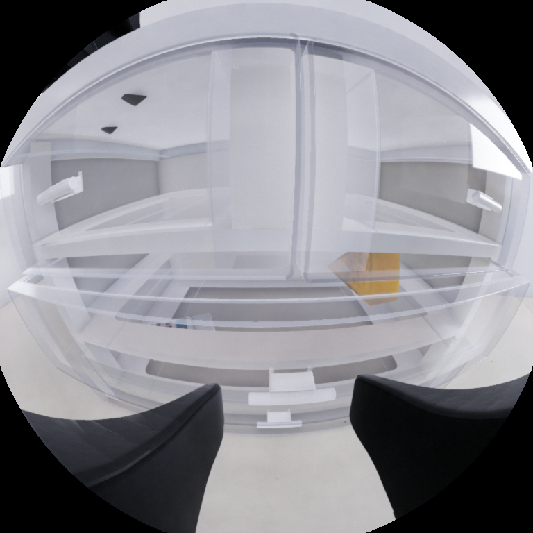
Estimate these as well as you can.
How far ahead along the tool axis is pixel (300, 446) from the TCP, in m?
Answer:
About 0.053 m, forward only.
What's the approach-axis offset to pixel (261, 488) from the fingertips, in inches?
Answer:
Looks like 0.9 in.
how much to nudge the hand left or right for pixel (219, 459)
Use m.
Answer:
I'd say 0.044 m to the left.
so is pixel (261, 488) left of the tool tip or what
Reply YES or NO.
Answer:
YES
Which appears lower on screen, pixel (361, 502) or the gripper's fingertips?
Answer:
In the photo, pixel (361, 502) appears lower than the gripper's fingertips.
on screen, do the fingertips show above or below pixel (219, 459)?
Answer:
The fingertips appear above pixel (219, 459) in the picture.
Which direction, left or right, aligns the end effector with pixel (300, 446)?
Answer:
From what I can see, right.
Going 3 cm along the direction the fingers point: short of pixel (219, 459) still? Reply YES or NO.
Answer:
YES
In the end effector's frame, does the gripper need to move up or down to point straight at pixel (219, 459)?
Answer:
It's down.
